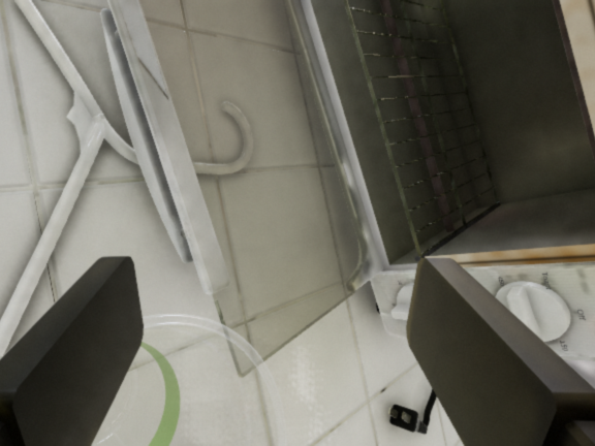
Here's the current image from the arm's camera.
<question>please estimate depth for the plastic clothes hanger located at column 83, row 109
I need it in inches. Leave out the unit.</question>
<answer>7.5</answer>
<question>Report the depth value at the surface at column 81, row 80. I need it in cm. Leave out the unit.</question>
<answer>19.1</answer>
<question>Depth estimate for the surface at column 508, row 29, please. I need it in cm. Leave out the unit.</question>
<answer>37.7</answer>
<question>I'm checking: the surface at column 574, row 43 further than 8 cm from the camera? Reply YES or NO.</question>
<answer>YES</answer>
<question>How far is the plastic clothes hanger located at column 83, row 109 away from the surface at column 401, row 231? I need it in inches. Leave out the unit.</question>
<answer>10.5</answer>
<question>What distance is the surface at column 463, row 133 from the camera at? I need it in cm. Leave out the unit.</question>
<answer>43.3</answer>
